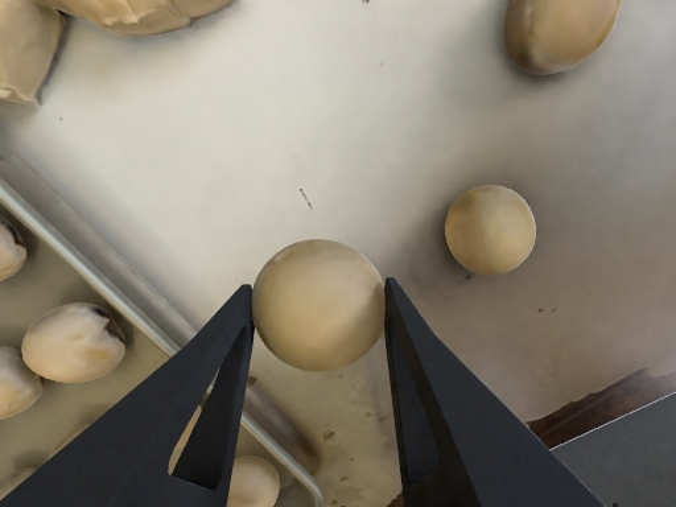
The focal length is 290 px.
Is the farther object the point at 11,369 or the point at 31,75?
the point at 11,369

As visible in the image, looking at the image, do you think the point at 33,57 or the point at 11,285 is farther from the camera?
the point at 11,285

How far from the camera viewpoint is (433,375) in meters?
0.065

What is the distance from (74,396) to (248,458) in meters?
0.151

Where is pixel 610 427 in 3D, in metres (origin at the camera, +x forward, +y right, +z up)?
(0.294, 0.277, -0.177)

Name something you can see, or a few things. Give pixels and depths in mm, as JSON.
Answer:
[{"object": "pale ball", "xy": [495, 244], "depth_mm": 159}]

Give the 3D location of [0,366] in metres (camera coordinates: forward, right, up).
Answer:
(0.198, -0.231, -0.077)

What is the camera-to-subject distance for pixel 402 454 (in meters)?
0.091

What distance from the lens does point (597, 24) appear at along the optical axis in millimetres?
138

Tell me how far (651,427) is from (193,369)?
0.417m

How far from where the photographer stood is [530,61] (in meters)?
0.155

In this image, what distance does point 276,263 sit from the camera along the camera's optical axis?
10.6cm

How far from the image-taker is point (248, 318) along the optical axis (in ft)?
0.354

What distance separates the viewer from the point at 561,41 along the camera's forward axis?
143 millimetres

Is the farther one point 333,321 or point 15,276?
point 15,276

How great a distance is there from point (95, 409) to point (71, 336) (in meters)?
0.104

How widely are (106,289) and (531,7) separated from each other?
27.3 cm

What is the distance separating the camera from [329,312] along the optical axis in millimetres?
99
